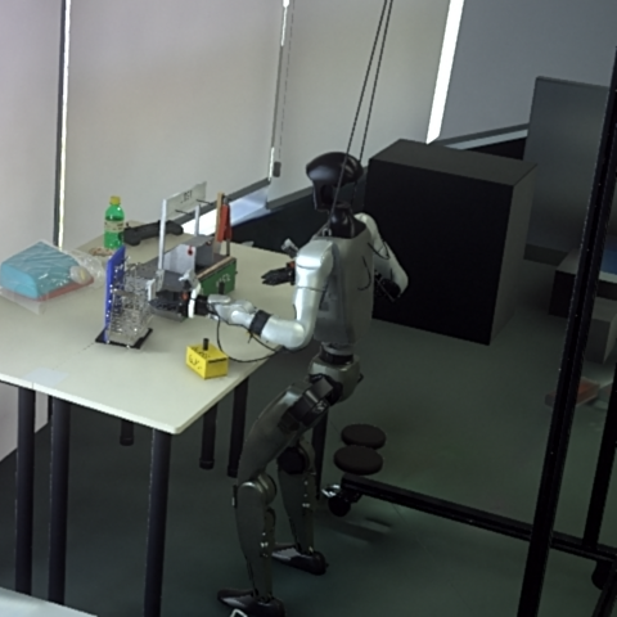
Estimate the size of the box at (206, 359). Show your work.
Actual size ≈ 11.6 cm
Edge pixels: (190, 345), (225, 376)
Apparent size = √((225 − 190)² + (376 − 345)²) = 47 px
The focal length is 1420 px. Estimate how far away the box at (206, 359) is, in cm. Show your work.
Distance from the camera = focal length × actual size ÷ apparent size = 1420 × 11.6 ÷ 47 = 350.5 cm
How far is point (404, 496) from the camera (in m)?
4.277
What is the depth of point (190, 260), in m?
3.803
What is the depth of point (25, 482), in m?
3.518
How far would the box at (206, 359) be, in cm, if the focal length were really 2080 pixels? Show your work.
Distance from the camera = focal length × actual size ÷ apparent size = 2080 × 11.6 ÷ 47 = 513.4 cm
